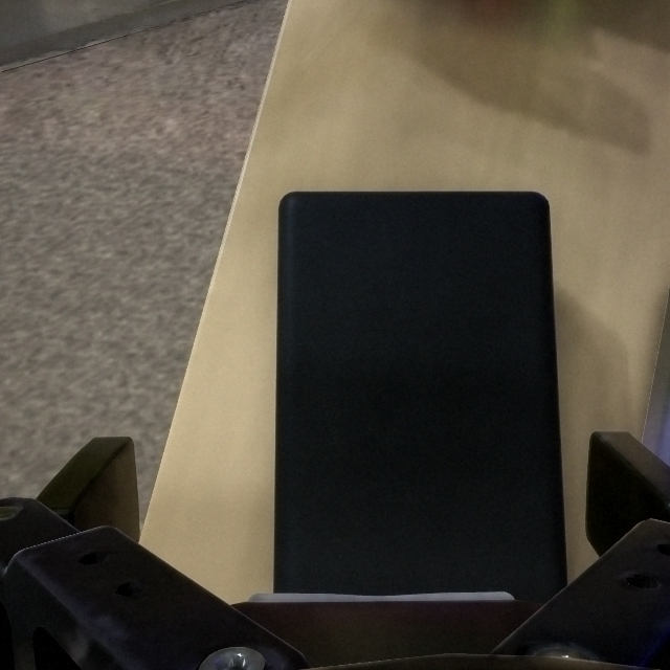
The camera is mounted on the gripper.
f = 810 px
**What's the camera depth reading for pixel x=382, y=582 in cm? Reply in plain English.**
The camera is 20.1 centimeters from pixel x=382, y=582.

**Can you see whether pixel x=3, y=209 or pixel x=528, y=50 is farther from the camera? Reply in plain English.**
My answer is pixel x=3, y=209.

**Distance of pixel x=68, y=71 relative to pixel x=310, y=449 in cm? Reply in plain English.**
Just about 100.6 centimeters.

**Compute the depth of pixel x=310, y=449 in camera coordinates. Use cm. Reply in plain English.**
Roughly 20.6 centimeters from the viewpoint.

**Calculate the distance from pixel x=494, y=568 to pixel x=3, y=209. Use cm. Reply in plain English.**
It comes to 97.8 centimeters.

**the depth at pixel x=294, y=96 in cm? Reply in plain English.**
That's 27.5 centimeters.

